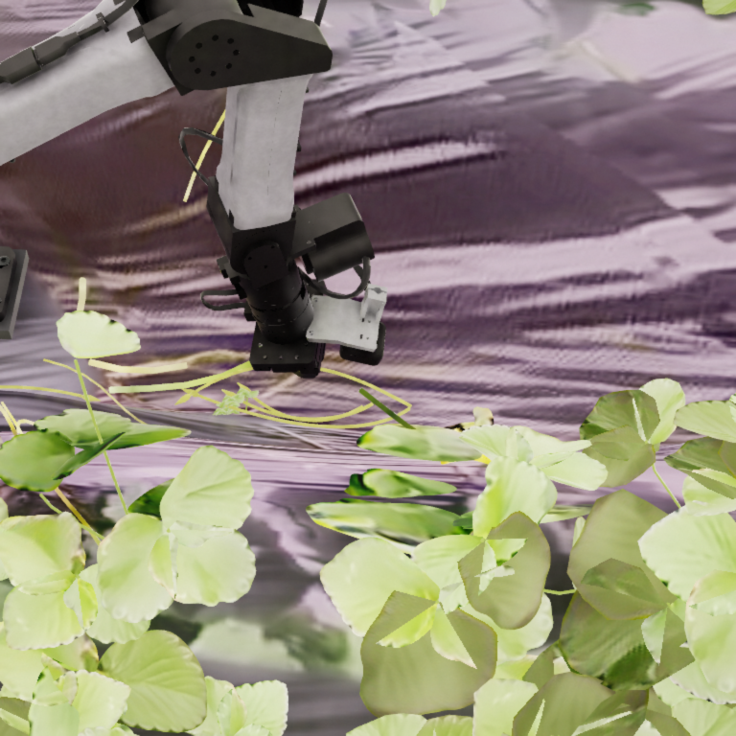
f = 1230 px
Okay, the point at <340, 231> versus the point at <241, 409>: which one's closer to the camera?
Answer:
The point at <340, 231>.
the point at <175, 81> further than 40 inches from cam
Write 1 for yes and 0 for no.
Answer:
0
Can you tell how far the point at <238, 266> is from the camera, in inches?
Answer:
~42.5 inches.
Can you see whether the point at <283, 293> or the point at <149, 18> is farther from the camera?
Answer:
The point at <283, 293>.
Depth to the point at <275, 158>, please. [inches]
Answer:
~39.2 inches.
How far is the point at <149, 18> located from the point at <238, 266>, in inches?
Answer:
~10.1 inches.
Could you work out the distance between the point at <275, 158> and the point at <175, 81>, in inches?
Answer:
~5.5 inches.
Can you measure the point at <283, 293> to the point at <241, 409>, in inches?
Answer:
~8.5 inches.
